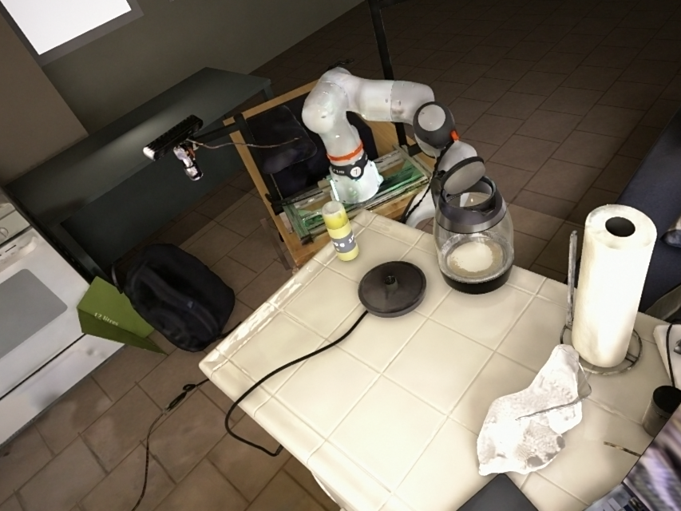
> I'm trying to tell which is farther from the camera, the backpack near (x=191, y=303) or the paper towel stand near (x=572, y=260).
backpack
> Which is the closer of the two, the white plastic bag near (x=533, y=437) or the glass electric kettle near (x=486, y=264)?
white plastic bag
> Quick one: the white paper towel roll near (x=610, y=253) or the spot at (x=85, y=355), which is farther out from the camera?
spot at (x=85, y=355)
> Depth estimate for the spot at (x=370, y=194), please. Report lengths in mm. Just the number.
1544
> Distance of the spot at (x=591, y=342) from the lens (mm)? Just the number.
758
> Estimate the distance between the camera and the spot at (x=264, y=153). Report lengths in mm. Just the number.
1621
